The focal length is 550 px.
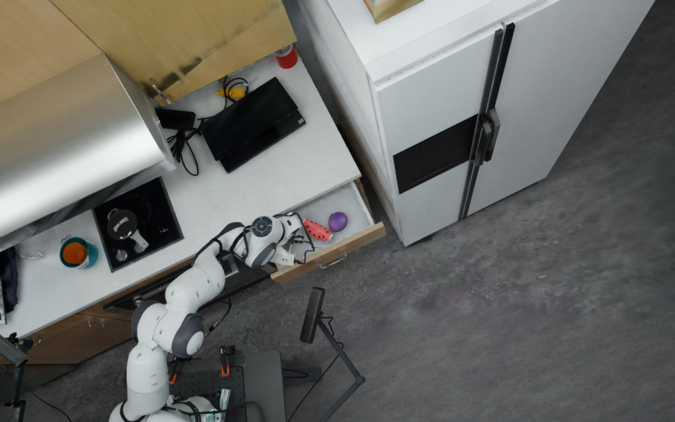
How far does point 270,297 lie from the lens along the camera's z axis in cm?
282.2

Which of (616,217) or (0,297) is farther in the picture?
(616,217)

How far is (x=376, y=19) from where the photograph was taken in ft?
3.84

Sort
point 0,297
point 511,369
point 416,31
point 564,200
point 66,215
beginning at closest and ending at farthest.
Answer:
1. point 416,31
2. point 66,215
3. point 0,297
4. point 511,369
5. point 564,200

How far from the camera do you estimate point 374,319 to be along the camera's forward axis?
271.6 centimetres

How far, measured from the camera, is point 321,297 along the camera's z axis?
1699 millimetres

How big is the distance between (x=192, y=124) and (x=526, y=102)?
4.062ft

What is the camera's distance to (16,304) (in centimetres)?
206.0

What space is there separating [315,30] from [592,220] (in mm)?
1710

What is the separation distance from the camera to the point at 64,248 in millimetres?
2018

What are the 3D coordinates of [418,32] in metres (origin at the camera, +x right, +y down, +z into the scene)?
(0.174, -0.380, 1.167)

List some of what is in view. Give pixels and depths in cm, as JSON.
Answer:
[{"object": "wooden cabinet door", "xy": [78, 337], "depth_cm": 239.9}, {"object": "dark blue cloth", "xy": [6, 275], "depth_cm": 203.9}, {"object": "refrigerator", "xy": [436, 130], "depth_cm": 151.0}, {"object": "black power accessory", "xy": [171, 117], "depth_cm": 214.0}, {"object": "black laptop", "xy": [232, 129], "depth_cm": 203.6}]

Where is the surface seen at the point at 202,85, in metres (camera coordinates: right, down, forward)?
(-0.394, -0.367, 1.601)

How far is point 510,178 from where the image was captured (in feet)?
7.72

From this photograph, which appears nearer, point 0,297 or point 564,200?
point 0,297

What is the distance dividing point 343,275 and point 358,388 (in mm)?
556

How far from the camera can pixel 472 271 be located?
2.71 m

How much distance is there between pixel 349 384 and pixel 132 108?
1787 millimetres
